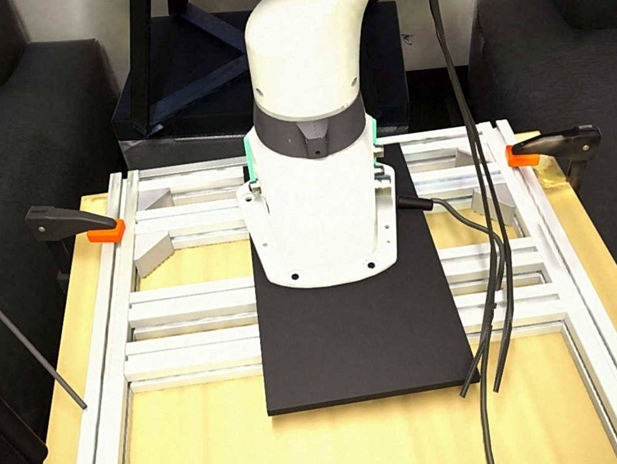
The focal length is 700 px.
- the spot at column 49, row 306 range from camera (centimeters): 155.7
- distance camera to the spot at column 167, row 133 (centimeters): 132.8
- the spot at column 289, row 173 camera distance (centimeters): 70.5
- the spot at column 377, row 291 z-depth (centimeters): 70.7
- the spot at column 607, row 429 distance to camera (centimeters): 62.5
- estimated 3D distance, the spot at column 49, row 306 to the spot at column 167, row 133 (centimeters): 52.2
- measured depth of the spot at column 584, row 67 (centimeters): 166.6
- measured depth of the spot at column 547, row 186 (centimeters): 85.6
